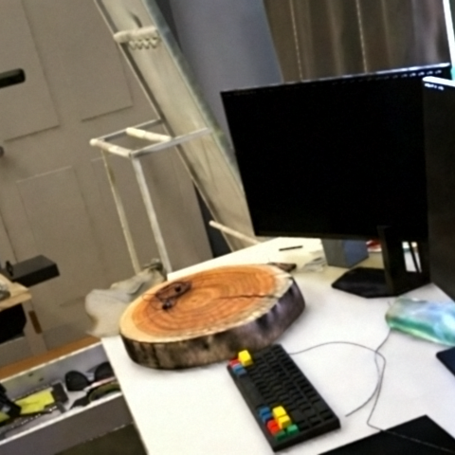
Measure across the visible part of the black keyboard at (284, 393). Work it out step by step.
Real size ~ 10.3 cm
Edges: (251, 412), (308, 380)
Apparent size = sqrt((308 - 251)**2 + (412 - 380)**2) = 65 px
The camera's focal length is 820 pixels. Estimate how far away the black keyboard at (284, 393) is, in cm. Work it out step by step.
Depth = focal length * real size / apparent size = 820 * 10.3 / 65 = 129.9 cm
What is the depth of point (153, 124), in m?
2.710
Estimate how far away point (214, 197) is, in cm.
278.6
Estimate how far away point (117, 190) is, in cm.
266.8
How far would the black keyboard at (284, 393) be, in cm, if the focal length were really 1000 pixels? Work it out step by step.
Depth = focal length * real size / apparent size = 1000 * 10.3 / 65 = 158.5 cm
